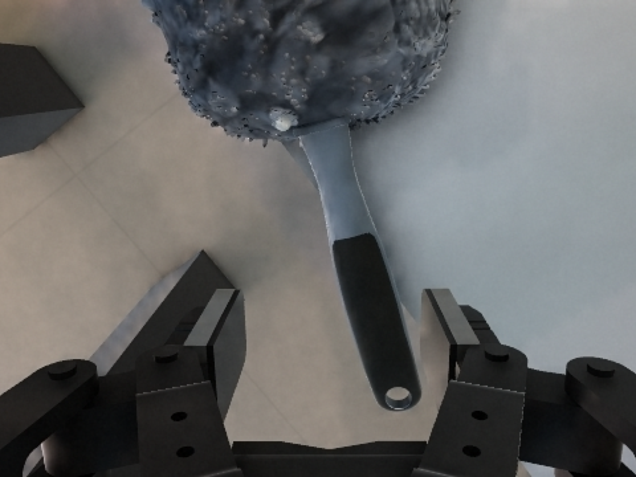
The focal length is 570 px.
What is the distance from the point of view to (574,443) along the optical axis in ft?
0.35

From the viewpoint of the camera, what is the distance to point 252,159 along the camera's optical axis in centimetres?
113.9

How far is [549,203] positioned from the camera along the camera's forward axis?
25.6 centimetres

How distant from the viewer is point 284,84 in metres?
0.20

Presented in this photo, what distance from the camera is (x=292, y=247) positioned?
118.7 cm

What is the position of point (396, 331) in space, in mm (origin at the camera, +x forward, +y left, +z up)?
(257, -36, -43)

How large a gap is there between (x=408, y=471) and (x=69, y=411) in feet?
0.20

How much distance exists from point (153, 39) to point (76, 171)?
0.31 m

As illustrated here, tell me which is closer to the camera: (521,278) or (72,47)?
(521,278)

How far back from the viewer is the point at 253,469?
0.273 feet

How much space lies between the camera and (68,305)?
4.069ft

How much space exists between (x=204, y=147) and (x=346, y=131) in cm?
95.3

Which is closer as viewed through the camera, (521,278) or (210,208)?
(521,278)

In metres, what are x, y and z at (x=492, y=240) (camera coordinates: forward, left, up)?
(0.261, -0.081, -0.001)

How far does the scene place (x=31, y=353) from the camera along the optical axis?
1.27 m

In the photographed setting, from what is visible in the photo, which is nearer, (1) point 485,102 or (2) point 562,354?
(1) point 485,102

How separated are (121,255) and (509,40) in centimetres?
109.3
